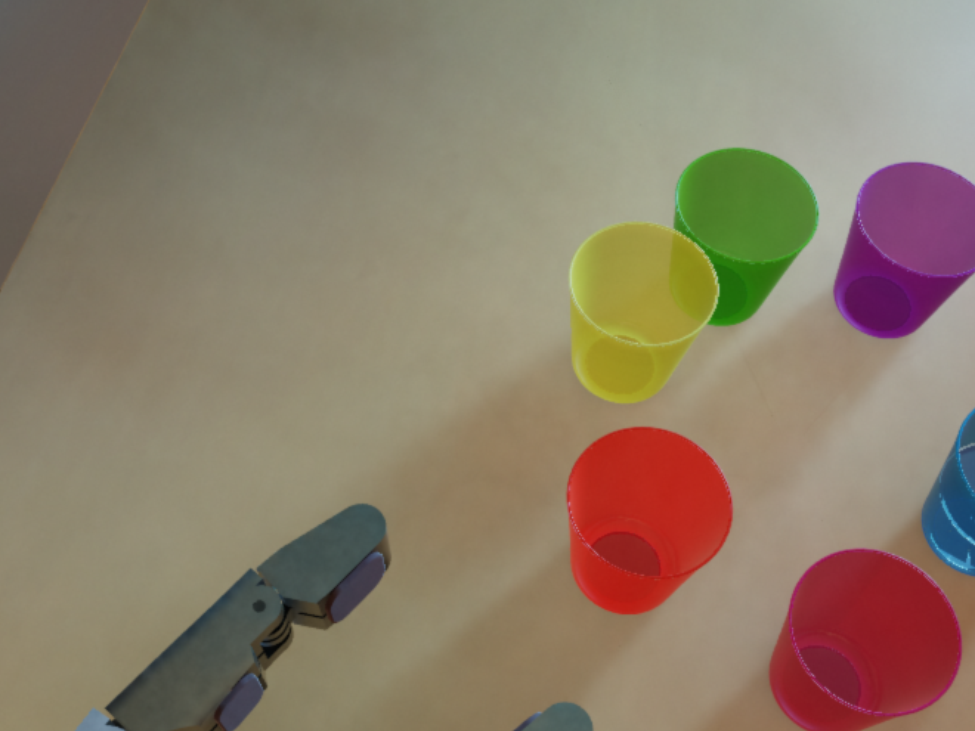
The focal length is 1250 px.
1. Would the red plastic cup at [625, 483] make it through a 50 millimetres-wide passage?
no
2. Determine the physical width of the purple plastic cup at [909, 234]. Reply in plain English.
A gripper closing on the purple plastic cup at [909, 234] needs an opening of about 101 millimetres.
3. Would the yellow plastic cup at [625, 290] make it through a 140 millimetres-wide passage?
yes
